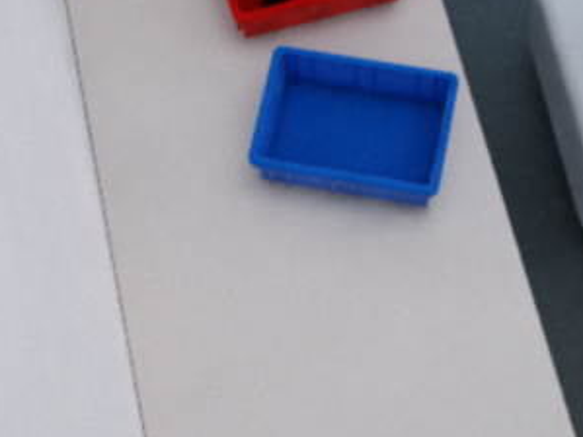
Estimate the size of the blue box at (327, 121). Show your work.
Physical size ~ 24.4 cm
Edge pixels: (259, 110), (448, 143)
Apparent size = sqrt((448 - 259)**2 + (143 - 110)**2) = 192 px
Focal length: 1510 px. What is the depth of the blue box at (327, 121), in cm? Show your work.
Distance = focal length * physical size / apparent size = 1510 * 24.4 / 192 = 191.9 cm
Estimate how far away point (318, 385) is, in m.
1.860
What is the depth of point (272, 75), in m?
1.958
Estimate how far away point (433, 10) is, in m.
2.064
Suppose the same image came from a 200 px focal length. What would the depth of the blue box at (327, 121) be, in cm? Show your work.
Distance = focal length * physical size / apparent size = 200 * 24.4 / 192 = 25.4 cm
